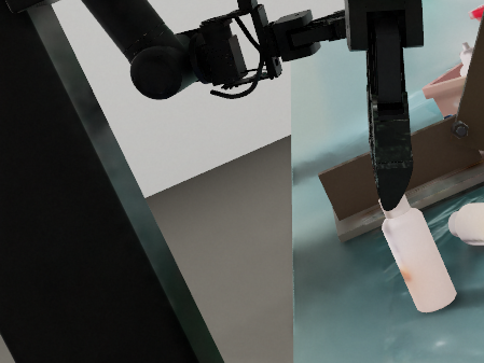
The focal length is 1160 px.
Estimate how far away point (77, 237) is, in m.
1.22
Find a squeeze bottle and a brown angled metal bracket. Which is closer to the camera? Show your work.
Squeeze bottle: pixel (403, 228), depth ≈ 90.2 cm
Brown angled metal bracket: pixel (468, 163), depth ≈ 128.6 cm
Depths: 90.2 < 128.6
Answer: squeeze bottle
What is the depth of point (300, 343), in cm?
98.3
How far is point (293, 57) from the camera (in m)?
1.59
